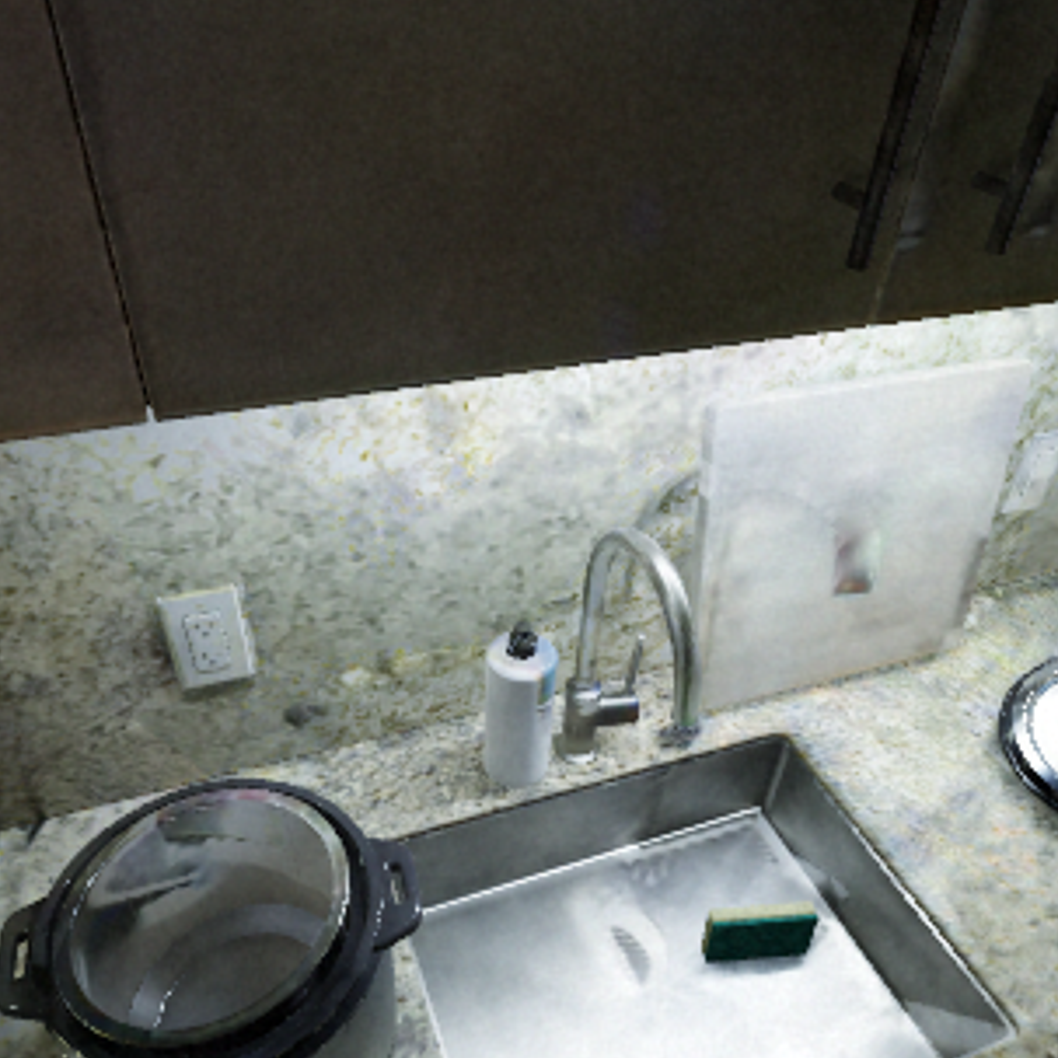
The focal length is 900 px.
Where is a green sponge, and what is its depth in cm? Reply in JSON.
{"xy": [769, 941], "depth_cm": 99.1}
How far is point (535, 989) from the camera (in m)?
0.98
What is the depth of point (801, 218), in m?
0.49
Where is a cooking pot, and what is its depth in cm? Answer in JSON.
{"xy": [218, 881], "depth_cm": 78.9}
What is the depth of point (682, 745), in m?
1.07
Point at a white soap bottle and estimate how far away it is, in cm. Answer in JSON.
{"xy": [529, 721], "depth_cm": 93.5}
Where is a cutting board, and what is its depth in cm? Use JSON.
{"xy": [874, 525], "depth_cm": 105.3}
